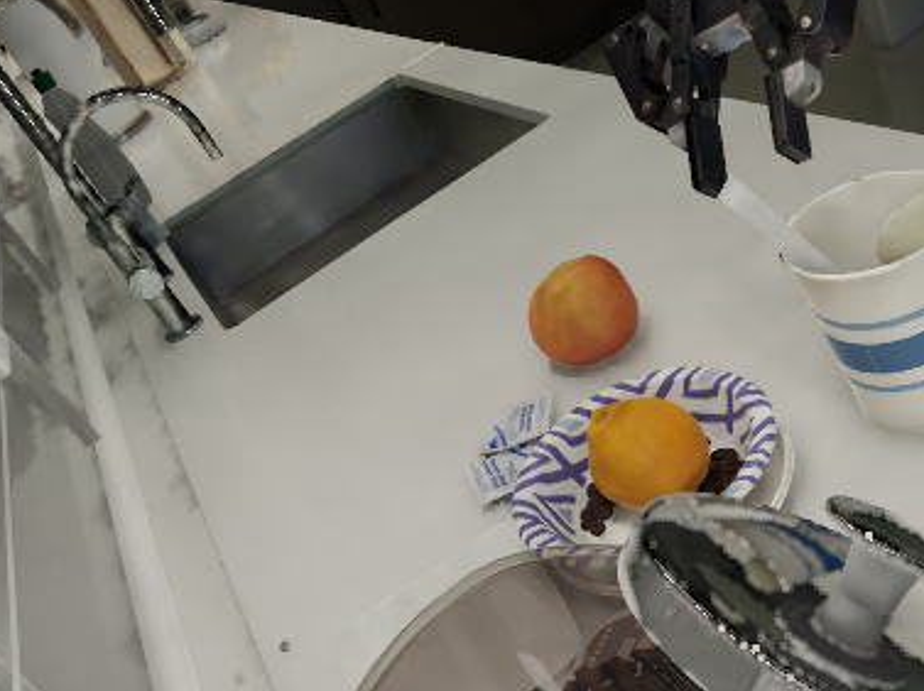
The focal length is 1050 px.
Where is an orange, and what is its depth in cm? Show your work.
Position in the image: (643, 432)
Edge pixels: (588, 468), (703, 430)
Size in pixels = sqrt((703 - 588)^2 + (468 - 430)^2) = 121 px
Actual size: about 6.4 cm
Depth = focal length * actual size / size in pixels = 1050 * 6.4 / 121 = 55.5 cm
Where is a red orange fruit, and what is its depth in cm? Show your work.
Position in the image: (586, 329)
Edge pixels: (537, 343), (627, 283)
Size in pixels = sqrt((627 - 537)^2 + (343 - 283)^2) = 108 px
Actual size: about 7.3 cm
Depth = focal length * actual size / size in pixels = 1050 * 7.3 / 108 = 71.0 cm
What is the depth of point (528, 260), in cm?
88.9
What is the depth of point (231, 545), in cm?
74.4
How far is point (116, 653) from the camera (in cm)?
46.6
